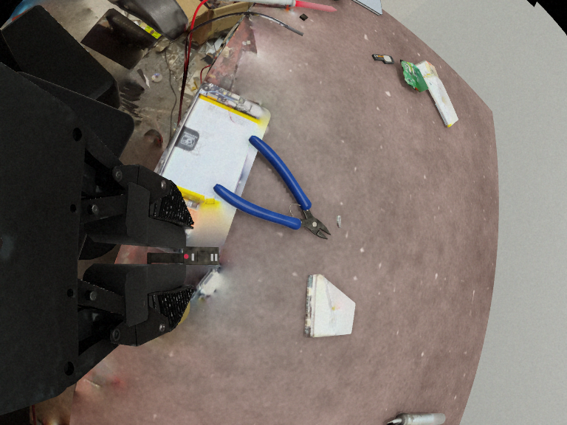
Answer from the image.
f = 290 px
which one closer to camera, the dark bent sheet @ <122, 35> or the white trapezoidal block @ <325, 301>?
The white trapezoidal block
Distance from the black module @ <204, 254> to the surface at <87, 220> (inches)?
Roughly 4.5 in
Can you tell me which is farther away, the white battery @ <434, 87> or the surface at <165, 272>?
The white battery @ <434, 87>
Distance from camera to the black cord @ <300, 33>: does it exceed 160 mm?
Yes
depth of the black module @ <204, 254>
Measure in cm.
Roughly 19.9 cm
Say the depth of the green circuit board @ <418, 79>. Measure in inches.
Roughly 15.5 in
